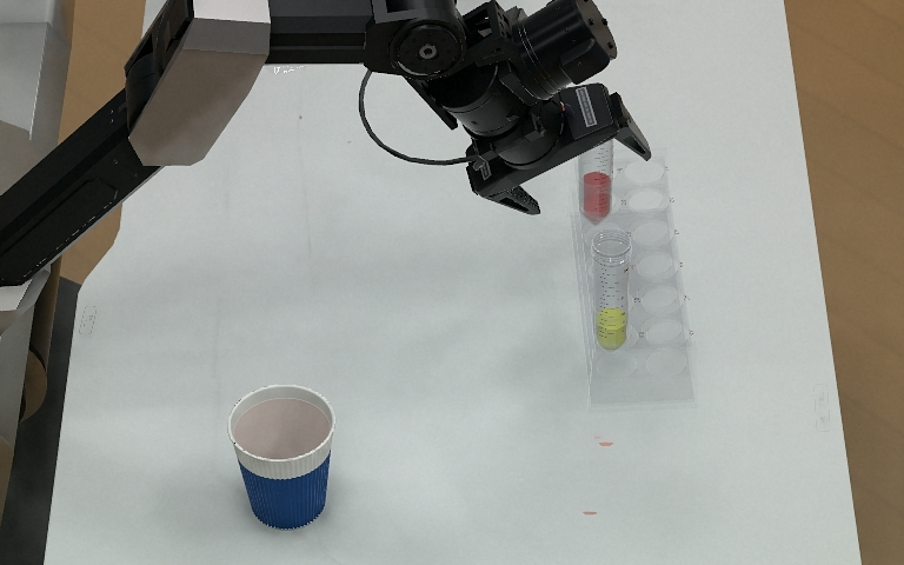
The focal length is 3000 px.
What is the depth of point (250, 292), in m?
2.37
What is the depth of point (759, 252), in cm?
239.2
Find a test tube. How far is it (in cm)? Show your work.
Pixel: (609, 266)
Edge pixels: (611, 228), (611, 315)
Size in the image = 315 − 228 = 87 px
True size ≈ 6.8 cm
Depth = focal length × true size ÷ size in the image = 3000 × 6.8 ÷ 87 = 234.5 cm
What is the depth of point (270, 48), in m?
2.08
